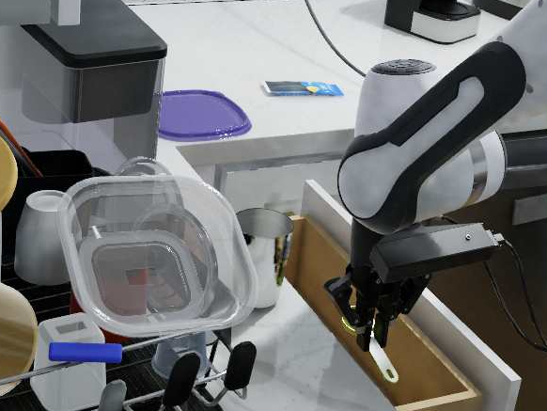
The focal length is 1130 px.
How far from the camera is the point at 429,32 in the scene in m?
2.168

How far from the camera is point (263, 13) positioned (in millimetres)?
2229

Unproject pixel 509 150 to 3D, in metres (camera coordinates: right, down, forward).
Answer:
(0.408, -0.096, 1.947)

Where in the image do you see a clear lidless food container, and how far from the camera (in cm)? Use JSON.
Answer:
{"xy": [120, 280], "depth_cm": 96.6}

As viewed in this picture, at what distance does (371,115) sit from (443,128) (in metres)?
0.184

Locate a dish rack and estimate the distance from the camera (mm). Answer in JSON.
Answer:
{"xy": [236, 379], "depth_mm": 989}

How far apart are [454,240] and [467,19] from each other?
1061mm

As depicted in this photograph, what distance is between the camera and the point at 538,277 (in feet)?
6.991

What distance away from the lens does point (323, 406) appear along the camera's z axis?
1.130 m

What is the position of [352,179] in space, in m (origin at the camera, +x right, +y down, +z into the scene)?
(0.076, -0.025, 1.085)

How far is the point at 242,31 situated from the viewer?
2119 mm

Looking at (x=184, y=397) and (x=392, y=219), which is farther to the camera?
(x=392, y=219)

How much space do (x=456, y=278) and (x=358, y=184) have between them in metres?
1.001

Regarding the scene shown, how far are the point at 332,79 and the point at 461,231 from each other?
0.767 meters

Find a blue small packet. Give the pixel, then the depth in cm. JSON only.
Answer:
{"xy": [319, 89], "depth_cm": 186.6}

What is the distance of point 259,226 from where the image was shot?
1289 mm

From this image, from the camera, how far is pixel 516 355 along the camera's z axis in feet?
7.243

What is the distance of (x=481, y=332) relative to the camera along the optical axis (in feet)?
7.001

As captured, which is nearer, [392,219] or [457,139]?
[457,139]
